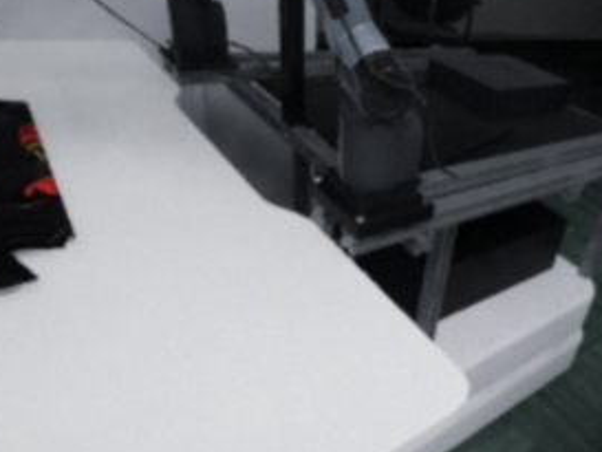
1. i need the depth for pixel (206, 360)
489 mm
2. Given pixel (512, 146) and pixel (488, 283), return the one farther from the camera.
Pixel (488, 283)
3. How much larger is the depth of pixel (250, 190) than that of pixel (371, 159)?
184 mm
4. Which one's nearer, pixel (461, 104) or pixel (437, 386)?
Pixel (437, 386)
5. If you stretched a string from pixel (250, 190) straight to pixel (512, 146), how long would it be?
487 mm
